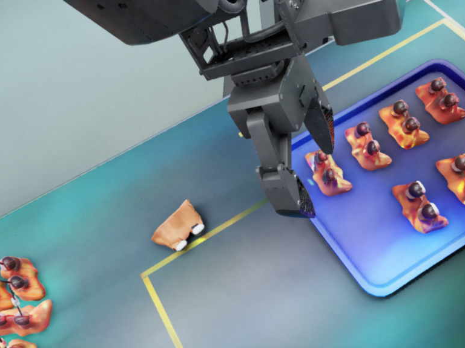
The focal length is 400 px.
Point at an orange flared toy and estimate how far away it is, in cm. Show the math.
Location: (173, 237)
Edge pixels: (165, 245), (197, 213)
Size in the image = √((197 − 165)² + (245 − 213)²) = 45 px
True size ≈ 6.2 cm
Depth = focal length × true size ÷ size in the image = 400 × 6.2 ÷ 45 = 55.1 cm
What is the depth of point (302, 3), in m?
0.310
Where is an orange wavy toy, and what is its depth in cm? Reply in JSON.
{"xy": [20, 267], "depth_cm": 56.8}
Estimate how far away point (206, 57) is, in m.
1.751
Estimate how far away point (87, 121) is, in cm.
168.5
